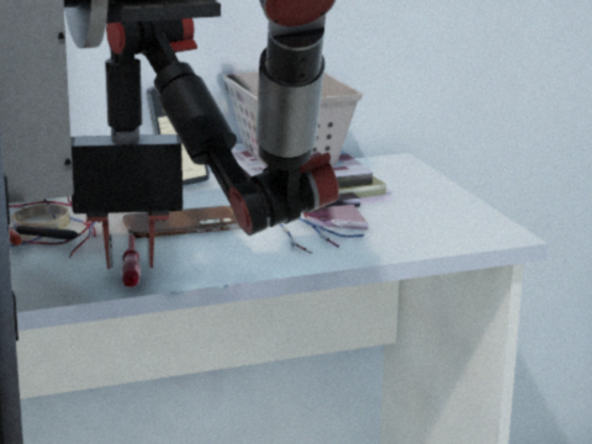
### The red screwdriver near (133, 255) and the surface at (0, 51): which of them is farther from the lens?
red screwdriver near (133, 255)

### Does the surface at (4, 318) or the surface at (334, 133) sit farther from the camera?
surface at (334, 133)

### From where the camera sits, does the tape roll near (26, 212) lie nearer than the surface at (284, 329)? Write 1 for yes and 0 for no.
1

